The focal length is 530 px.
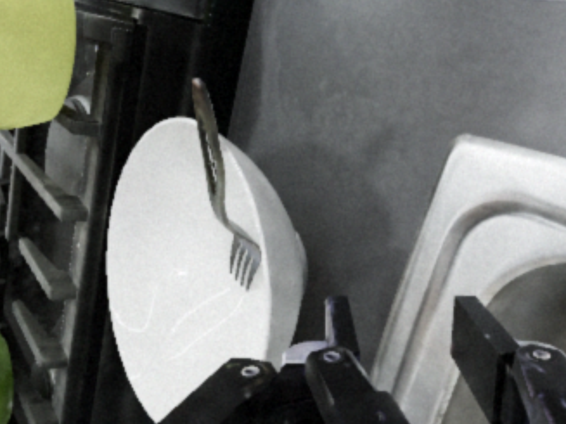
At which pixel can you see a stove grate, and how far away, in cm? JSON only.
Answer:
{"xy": [97, 180], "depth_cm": 35.4}

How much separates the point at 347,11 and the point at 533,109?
0.127m

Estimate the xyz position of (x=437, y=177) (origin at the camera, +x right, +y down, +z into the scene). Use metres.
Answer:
(0.073, -0.016, 0.247)

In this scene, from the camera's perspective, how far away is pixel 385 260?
275 mm

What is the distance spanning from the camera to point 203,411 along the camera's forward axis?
0.102 meters

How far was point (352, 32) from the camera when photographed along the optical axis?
0.954 feet

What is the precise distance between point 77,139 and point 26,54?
15.5cm

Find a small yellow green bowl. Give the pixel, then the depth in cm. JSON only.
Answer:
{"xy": [19, 71], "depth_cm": 30.1}

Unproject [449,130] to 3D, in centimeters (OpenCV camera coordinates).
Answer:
(7.8, -3.8, 24.4)

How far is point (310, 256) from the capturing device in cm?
32.0

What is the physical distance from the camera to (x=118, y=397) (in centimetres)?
42.6

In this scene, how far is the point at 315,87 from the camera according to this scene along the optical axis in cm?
31.4

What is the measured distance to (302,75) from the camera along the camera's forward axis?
324mm

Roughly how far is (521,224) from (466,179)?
31mm

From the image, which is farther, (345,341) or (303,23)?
(303,23)

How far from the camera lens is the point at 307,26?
32.0cm

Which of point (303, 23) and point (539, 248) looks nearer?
point (539, 248)

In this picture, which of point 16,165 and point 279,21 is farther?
point 16,165

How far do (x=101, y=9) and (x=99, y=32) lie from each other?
5.1cm
